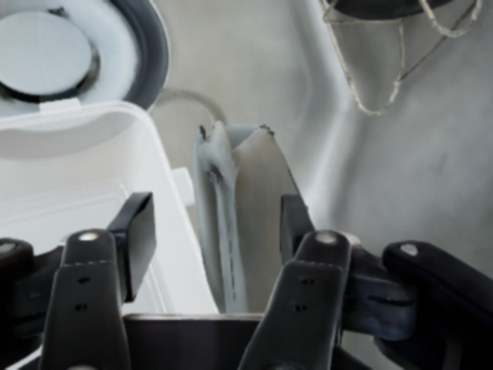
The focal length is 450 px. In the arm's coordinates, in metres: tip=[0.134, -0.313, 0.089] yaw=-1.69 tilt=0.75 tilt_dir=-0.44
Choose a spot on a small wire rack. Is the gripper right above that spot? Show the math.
Small wire rack: pixel (325, 17)
Spot straight below the gripper: (167, 279)
Gap right in the picture ≈ 0.085 m
Gap up in the picture ≈ 0.165 m
Picture right, in the arm's axes = (cos(yaw), sin(yaw)) = (cos(-1.69), sin(-1.69)) = (-0.119, -0.993)
Picture up, in the arm's axes = (-sin(yaw), cos(yaw)) = (0.993, -0.119)
Move = gap right × picture right + gap up × picture up = 0.085 × (-0.119, -0.993) + 0.165 × (0.993, -0.119) = (0.154, -0.104) m
Target = tip + move = (0.134, -0.313) + (0.154, -0.104) = (0.288, -0.417) m
Distance to move = √(0.154² + (-0.104)²) = 0.186 m
Lined up (within 0.02 m)? 0.186 ≥ 0.02, so no
